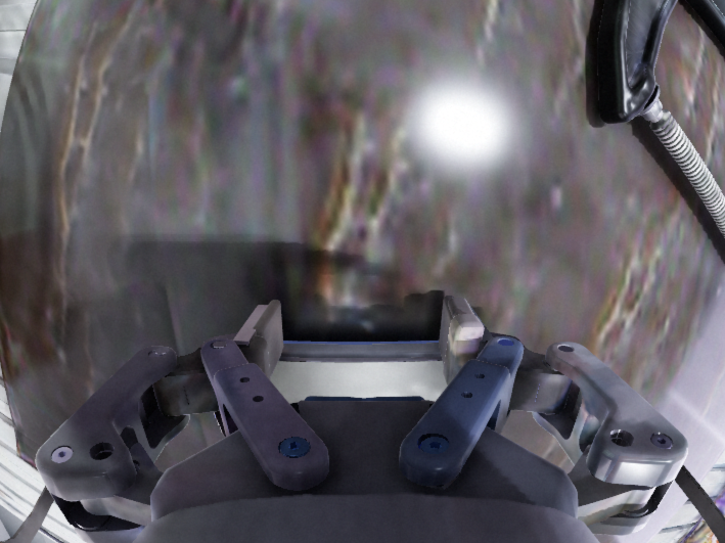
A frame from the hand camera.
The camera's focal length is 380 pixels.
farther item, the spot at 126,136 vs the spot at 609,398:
The spot at 126,136.
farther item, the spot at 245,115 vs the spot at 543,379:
The spot at 245,115.
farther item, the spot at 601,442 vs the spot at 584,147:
The spot at 584,147.
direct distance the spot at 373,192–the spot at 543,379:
9.6 cm.
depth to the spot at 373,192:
15.2 cm.
